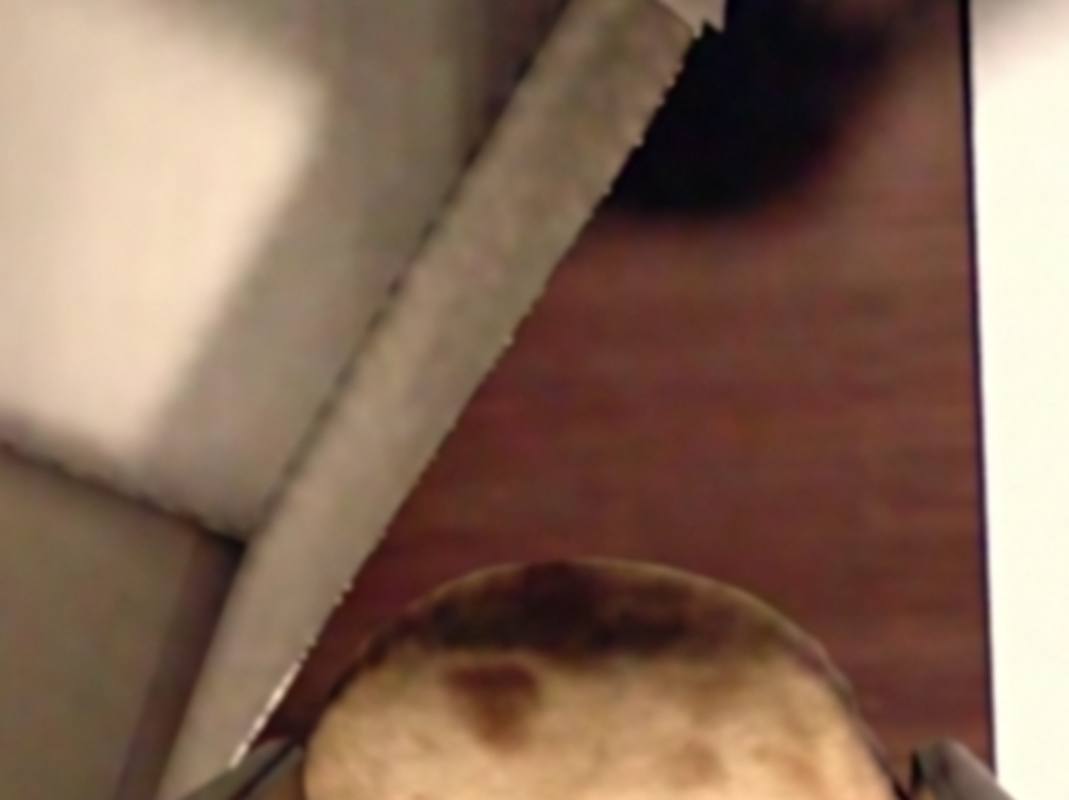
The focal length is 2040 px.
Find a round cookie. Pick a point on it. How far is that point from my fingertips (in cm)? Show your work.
Where the fingertips would meet: at (607, 789), depth ~ 12.7 cm
Round cookie: at (627, 758), depth ~ 11.6 cm
Forward = object depth - fingertip depth = 11.6 - 12.7 = -1.1 cm
Right of the fingertips ~ 0.2 cm
Down from the fingertips ~ -0.5 cm
Total distance = sqrt(forward**2 + right**2 + down**2) = sqrt((-1.1)**2 + 0.2**2 + (-0.5)**2) = 1.2 cm
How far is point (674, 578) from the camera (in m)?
0.115
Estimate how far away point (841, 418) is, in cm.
18.9
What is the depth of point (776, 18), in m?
0.164
